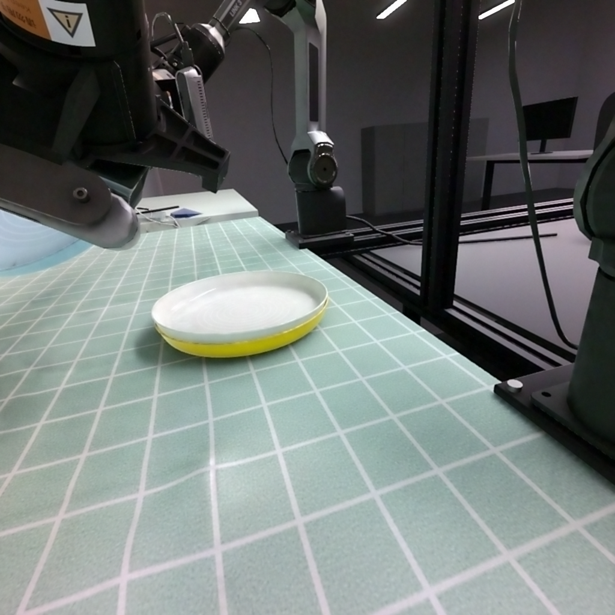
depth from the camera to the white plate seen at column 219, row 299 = 42.1 centimeters.
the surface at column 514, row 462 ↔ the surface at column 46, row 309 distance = 55.4 centimeters.
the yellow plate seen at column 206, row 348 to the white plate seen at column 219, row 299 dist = 12.8 centimeters.
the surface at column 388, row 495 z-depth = 18.0 centimeters.
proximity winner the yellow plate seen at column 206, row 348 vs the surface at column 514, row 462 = The surface at column 514, row 462.
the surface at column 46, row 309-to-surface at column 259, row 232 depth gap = 37.5 centimeters.
